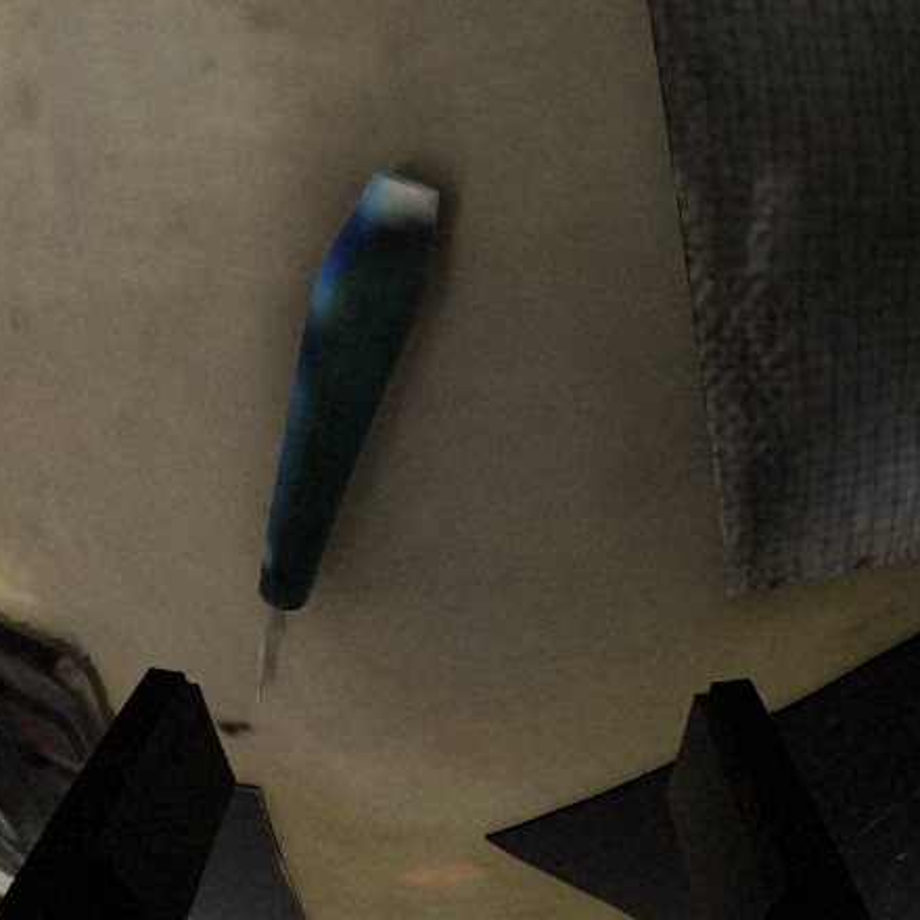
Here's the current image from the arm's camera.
Q1. Shift needed to aim at the spot at 716,72, excluding any forward motion (mm)? Digits only. Use signs: + is right and up.
A1. (43, 106)

Q2. How far is it from the fingertips to the spot at 730,594 (mm)? Digits only.
A2. 68

Q3. Please tell me the depth of the spot at 806,249 as seen from the camera. Give it in mm. Digits only.
A3. 93

Q4. You're trying to reach the spot at 806,249. Move left or right?
A4. right

